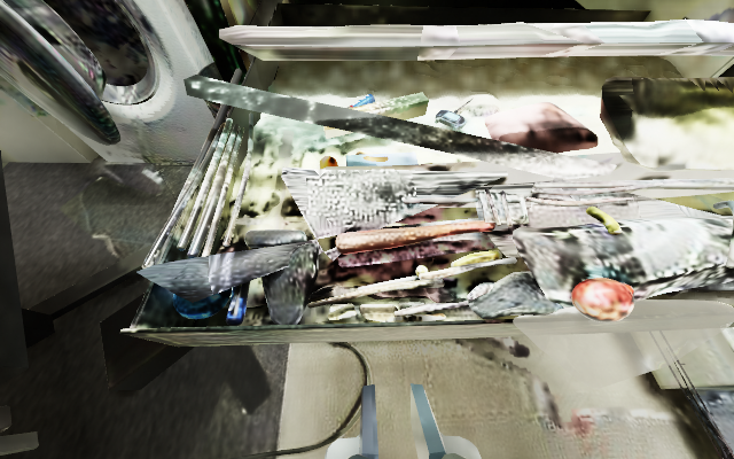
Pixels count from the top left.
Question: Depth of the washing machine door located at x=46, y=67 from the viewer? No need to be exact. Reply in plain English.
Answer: 58 centimeters.

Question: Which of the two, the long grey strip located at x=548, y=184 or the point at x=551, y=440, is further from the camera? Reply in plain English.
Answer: The point at x=551, y=440, it's more distant.

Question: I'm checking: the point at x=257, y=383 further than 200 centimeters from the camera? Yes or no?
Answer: No.

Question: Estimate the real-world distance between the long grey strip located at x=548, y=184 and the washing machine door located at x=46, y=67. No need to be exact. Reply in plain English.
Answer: Estimated: 102 centimeters.

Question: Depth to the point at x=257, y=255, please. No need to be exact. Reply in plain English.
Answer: 16 centimeters.

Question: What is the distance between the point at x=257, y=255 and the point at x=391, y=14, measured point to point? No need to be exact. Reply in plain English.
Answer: Roughly 49 centimeters in a straight line.

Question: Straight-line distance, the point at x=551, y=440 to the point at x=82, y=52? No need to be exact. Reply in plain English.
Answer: approx 172 centimeters

